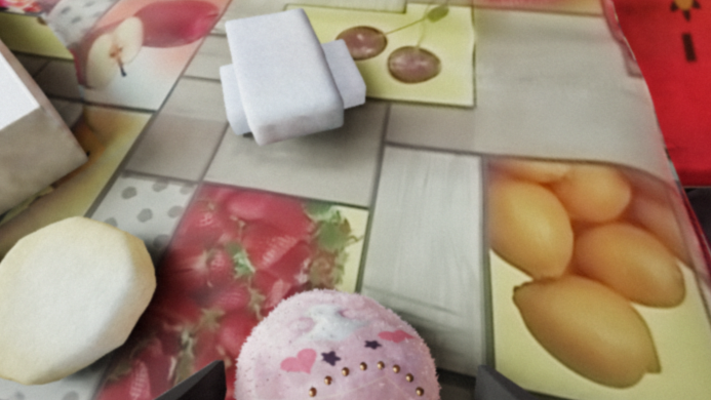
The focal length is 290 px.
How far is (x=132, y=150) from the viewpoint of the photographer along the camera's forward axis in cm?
18.2

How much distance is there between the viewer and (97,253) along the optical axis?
12.9cm

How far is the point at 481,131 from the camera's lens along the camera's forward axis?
182 mm

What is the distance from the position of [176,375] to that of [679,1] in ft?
2.052

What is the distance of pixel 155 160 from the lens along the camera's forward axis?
0.585 ft

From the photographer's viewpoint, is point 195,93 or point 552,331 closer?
point 552,331

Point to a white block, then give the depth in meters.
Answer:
(295, 81), 0.154 meters

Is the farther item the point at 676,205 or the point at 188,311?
the point at 676,205

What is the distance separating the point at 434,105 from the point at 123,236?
0.633ft

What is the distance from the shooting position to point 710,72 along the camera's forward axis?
33.2cm

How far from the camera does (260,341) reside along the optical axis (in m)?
0.099

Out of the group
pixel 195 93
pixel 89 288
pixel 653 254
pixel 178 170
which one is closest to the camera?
pixel 89 288

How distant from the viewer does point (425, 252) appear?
149 millimetres

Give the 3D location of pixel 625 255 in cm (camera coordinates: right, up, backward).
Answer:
(13.0, -2.7, -14.7)

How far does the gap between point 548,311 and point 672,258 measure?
7.1 centimetres

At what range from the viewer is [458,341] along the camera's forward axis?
0.130 meters

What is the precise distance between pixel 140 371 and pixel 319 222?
105mm

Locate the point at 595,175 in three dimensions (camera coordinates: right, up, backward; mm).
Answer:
(133, 14, -167)
